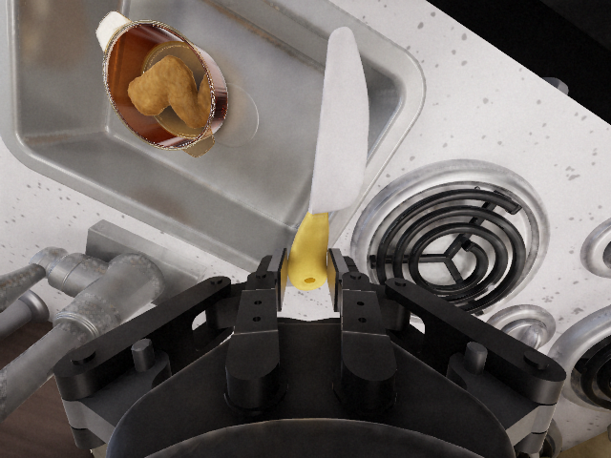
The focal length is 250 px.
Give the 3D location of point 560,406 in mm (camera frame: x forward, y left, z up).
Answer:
(254, -255, -178)

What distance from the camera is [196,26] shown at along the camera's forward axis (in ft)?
0.669

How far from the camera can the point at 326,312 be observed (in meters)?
0.230

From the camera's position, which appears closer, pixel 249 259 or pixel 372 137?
pixel 372 137

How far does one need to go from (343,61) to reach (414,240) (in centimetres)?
13.2

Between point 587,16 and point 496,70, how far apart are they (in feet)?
0.666

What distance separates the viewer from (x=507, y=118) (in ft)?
0.499

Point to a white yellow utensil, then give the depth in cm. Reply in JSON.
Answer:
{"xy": [308, 271], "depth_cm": 15.8}

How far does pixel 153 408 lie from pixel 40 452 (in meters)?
0.266

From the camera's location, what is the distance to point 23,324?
0.842ft

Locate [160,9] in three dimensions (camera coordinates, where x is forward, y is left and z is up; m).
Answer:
(0.201, 0.114, 0.174)

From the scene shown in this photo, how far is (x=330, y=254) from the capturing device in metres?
0.144

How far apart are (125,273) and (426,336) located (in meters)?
0.200

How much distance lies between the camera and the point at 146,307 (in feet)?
0.819

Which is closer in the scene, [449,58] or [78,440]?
[78,440]

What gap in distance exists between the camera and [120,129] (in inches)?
9.65

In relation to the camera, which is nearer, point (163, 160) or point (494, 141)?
point (494, 141)

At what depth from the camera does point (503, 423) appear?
5.9cm

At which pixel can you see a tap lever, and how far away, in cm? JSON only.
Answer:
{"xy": [21, 284], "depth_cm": 16.3}
